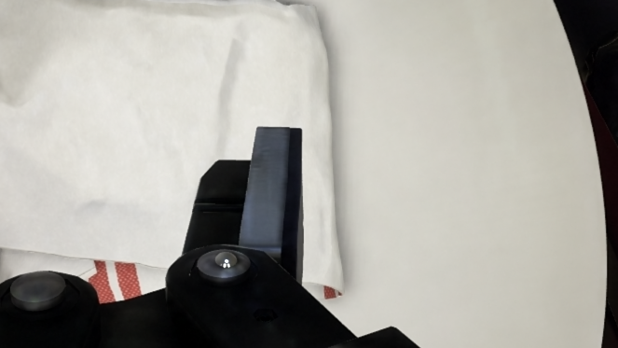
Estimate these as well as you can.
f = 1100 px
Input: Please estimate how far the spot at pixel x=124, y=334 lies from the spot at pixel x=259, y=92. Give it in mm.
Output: 395
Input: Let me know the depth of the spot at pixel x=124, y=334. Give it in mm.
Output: 114
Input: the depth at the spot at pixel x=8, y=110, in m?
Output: 0.507
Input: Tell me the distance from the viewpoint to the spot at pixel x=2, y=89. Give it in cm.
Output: 50.1
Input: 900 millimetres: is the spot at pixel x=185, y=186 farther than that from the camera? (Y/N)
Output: N
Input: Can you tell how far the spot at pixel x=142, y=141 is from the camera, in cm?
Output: 51.6
